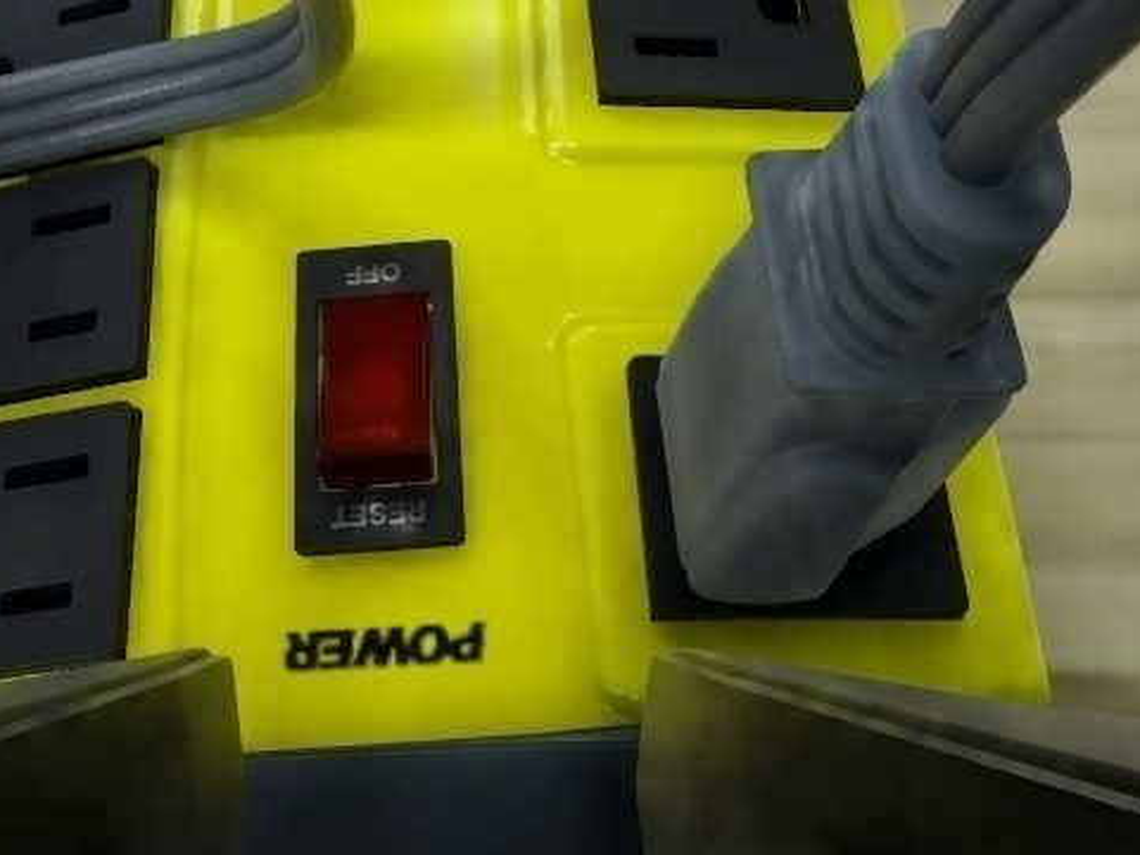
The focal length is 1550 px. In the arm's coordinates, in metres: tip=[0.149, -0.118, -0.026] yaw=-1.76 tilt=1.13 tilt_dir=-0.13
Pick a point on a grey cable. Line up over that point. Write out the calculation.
Grey cable: at (51, 100)
Spot straight below the gripper: (488, 846)
Error right in the picture ~ -0.043 m
Error up in the picture ~ 0.074 m
Picture right, in the arm's axes = (cos(yaw), sin(yaw)) = (cos(-1.76), sin(-1.76)) = (-0.188, -0.982)
Picture up, in the arm's axes = (-sin(yaw), cos(yaw)) = (0.982, -0.188)
Move = error right * picture right + error up * picture up = -0.043 * (-0.188, -0.982) + 0.074 * (0.982, -0.188) = (0.081, 0.028) m
Target = tip + move = (0.149, -0.118) + (0.081, 0.028) = (0.230, -0.090) m
Length of the move = sqrt(0.081**2 + 0.028**2) = 0.086 m
Lined up already (within 0.02 m)? 0.086 >= 0.02, so no
